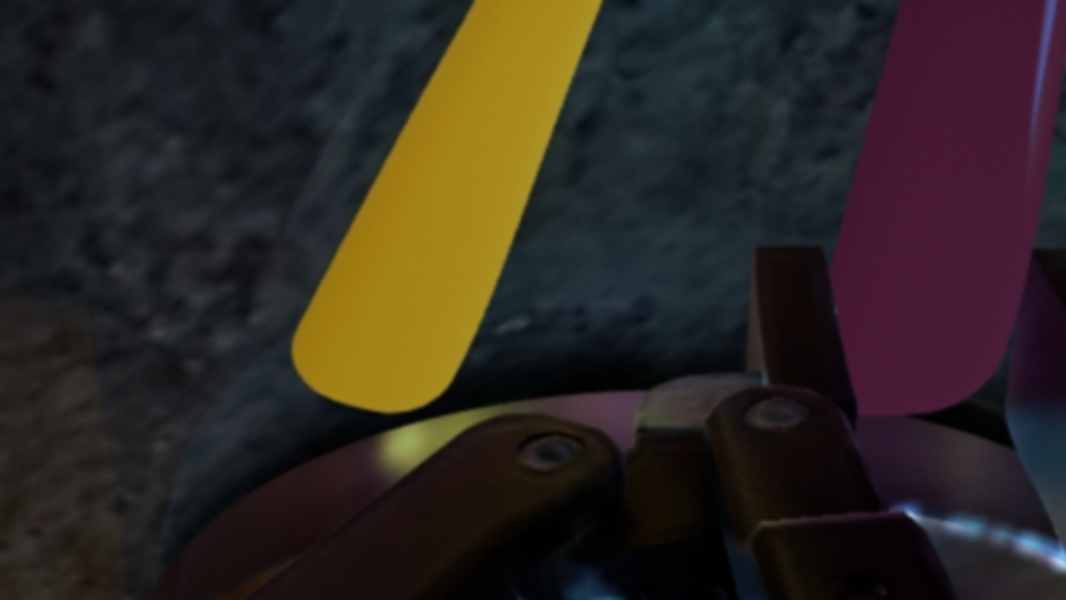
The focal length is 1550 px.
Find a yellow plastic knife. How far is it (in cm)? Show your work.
Location: (507, 108)
Endpoints: (387, 159), (517, 226)
Apparent size = √((517 − 387)² + (226 − 159)²) = 146 px
Physical size ≈ 1.8 cm
Distance = focal length × physical size ÷ apparent size = 1550 × 1.8 ÷ 146 = 19.1 cm
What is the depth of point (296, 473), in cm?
22.3
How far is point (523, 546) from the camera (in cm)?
11.1
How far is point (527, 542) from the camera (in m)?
0.112
